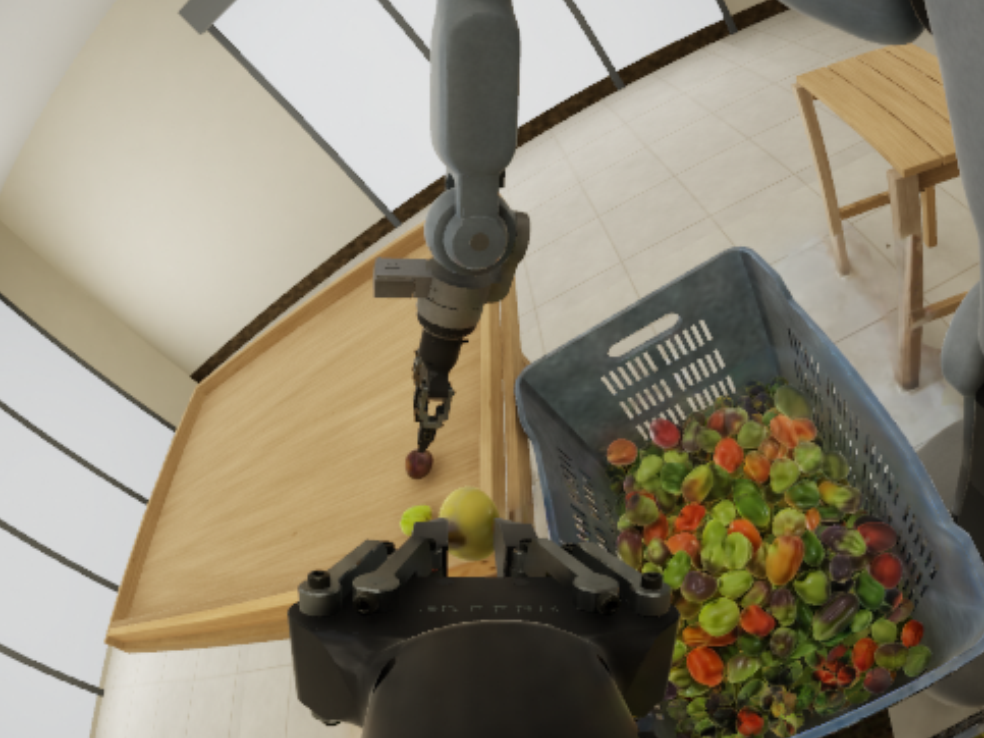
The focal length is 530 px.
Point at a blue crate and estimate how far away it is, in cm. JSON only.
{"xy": [962, 592], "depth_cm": 31.1}
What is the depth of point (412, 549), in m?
0.141
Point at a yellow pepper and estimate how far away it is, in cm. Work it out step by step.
Position in the image: (477, 514)
Opposite edges: (469, 487), (469, 560)
Span in pixels = 560 - 487 = 73 px
True span ~ 3.1 cm
Depth = focal length * true span / span in pixels = 530 * 3.1 / 73 = 22.5 cm
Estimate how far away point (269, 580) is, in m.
0.854
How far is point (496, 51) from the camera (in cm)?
38.7
